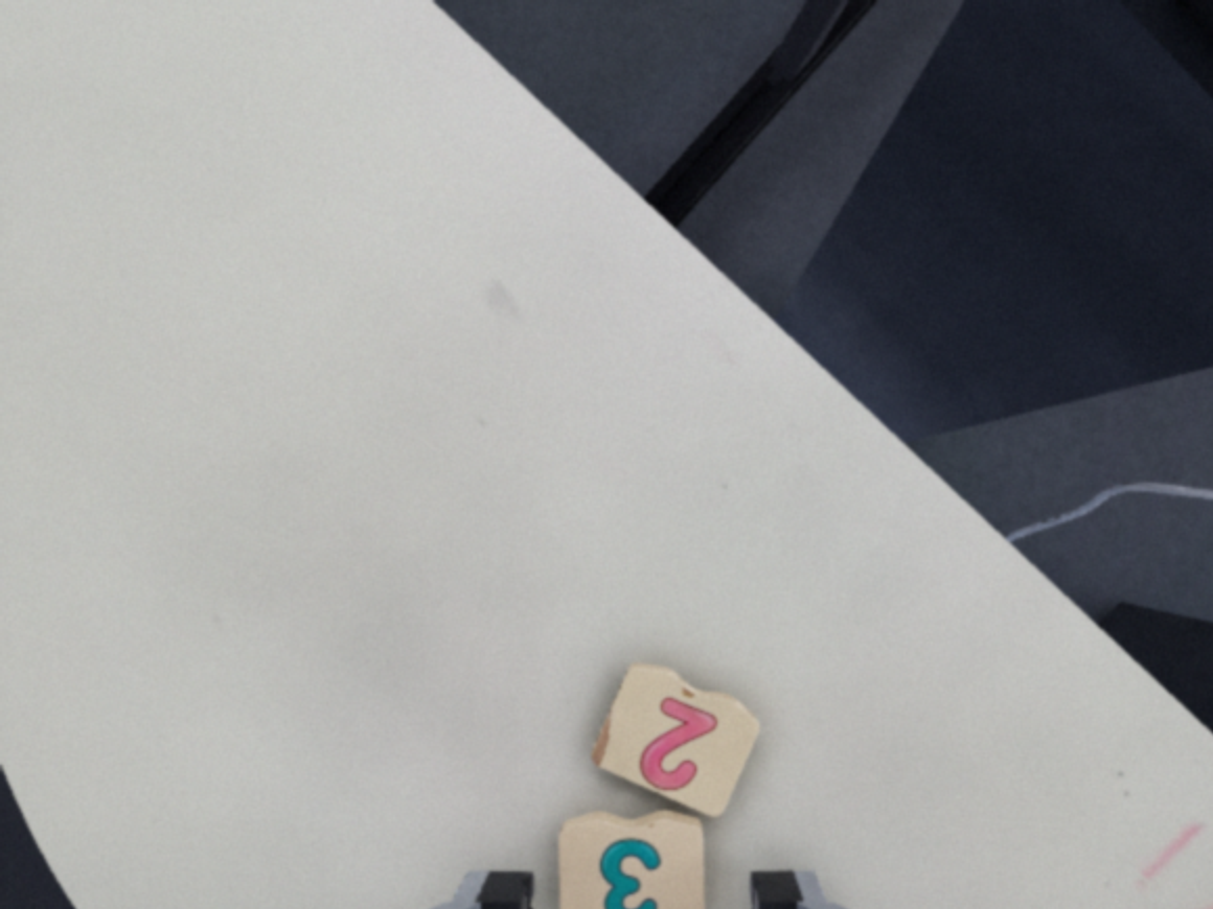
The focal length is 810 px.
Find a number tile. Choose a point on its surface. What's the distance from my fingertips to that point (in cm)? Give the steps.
Where the fingertips would meet: pixel (642, 899), depth ≈ 18.7 cm
Number tile: pixel (622, 889), depth ≈ 19.9 cm
Forward = object depth - fingertip depth = 19.9 - 18.7 = 1.2 cm
Right of the fingertips ≈ -0.5 cm
Down from the fingertips ≈ 0.3 cm
Straight-line distance = √(forward² + right² + down²) = √(1.2² + (-0.5)² + 0.3²) = 1.3 cm
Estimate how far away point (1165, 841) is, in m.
0.205
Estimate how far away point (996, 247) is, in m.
0.321
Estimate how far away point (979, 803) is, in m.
0.205
